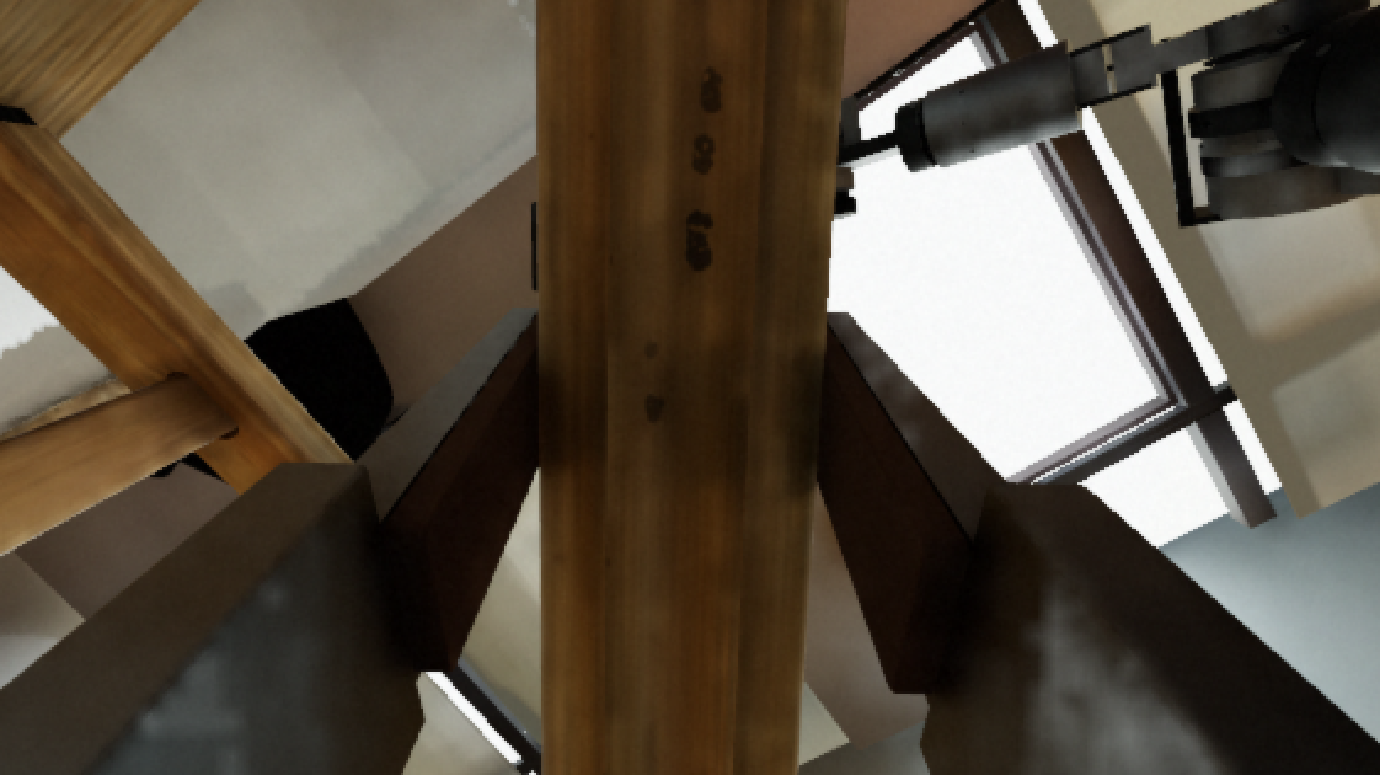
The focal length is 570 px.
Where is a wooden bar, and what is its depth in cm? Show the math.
Pixel: (47, 478)
Opposite edges: (10, 437), (57, 523)
Span in pixels = √((57 − 10)² + (523 − 437)²) = 98 px
Actual span ≈ 2.6 cm
Distance from the camera = focal length × actual span / span in pixels = 570 × 2.6 / 98 = 15.1 cm
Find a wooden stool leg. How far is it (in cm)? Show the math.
Pixel: (33, 242)
Opposite edges: (94, 356), (176, 270)
Span in pixels = √((176 − 94)² + (356 − 270)²) = 119 px
Actual span ≈ 4.0 cm
Distance from the camera = focal length × actual span / span in pixels = 570 × 4.0 / 119 = 19.2 cm
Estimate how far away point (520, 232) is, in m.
1.672
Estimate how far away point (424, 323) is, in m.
1.755
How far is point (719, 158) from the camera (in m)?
0.063
